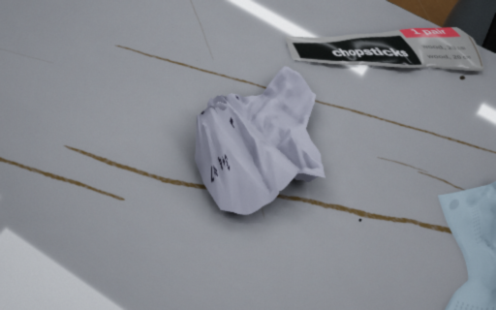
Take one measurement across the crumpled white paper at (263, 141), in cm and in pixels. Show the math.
Physical size ≈ 10.8 cm
Edges: (198, 169), (308, 122)
Apparent size = √((308 - 198)² + (169 - 122)²) = 120 px
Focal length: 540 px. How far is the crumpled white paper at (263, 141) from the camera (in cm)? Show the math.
Depth = focal length · physical size / apparent size = 540 · 10.8 / 120 = 48.6 cm
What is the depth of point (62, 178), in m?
0.465
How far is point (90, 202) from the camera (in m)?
0.457
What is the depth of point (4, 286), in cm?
42.0
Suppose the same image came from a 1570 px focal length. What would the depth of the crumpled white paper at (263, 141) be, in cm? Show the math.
Depth = focal length · physical size / apparent size = 1570 · 10.8 / 120 = 141.3 cm
